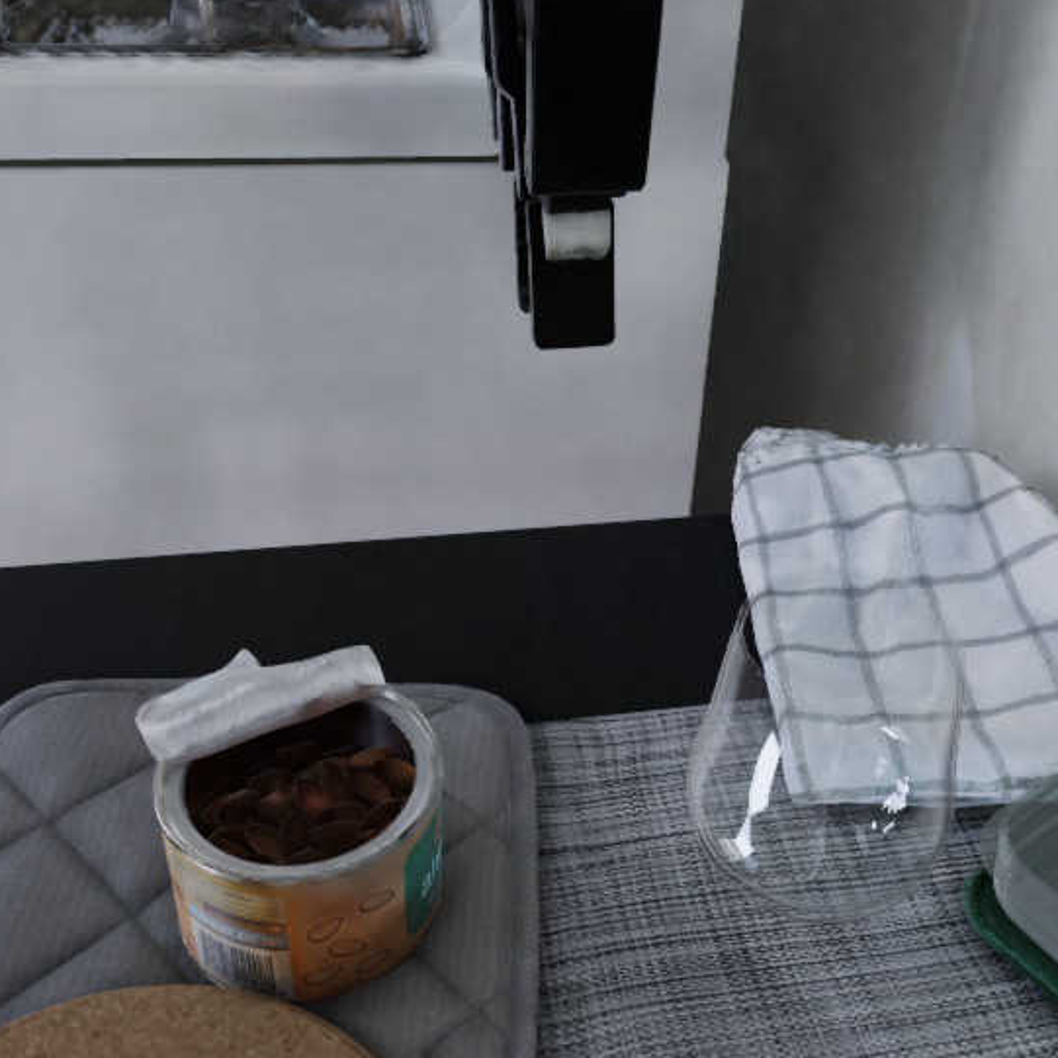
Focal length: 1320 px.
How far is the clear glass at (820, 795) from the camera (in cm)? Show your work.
True span ≈ 11.4 cm
Edge pixels: (811, 922), (837, 567)
Span in the image = √((837 - 811)² + (922 - 567)²) = 356 px
Distance = focal length × true span / span in the image = 1320 × 11.4 / 356 = 42.3 cm
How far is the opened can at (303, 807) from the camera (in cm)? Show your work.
True span ≈ 10.3 cm
Edge pixels: (274, 667), (343, 994)
Span in the image = √((343 - 274)² + (994 - 667)²) = 334 px
Distance = focal length × true span / span in the image = 1320 × 10.3 / 334 = 40.7 cm
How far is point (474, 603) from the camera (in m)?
0.585
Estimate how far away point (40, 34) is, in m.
0.737
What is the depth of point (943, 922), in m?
0.458
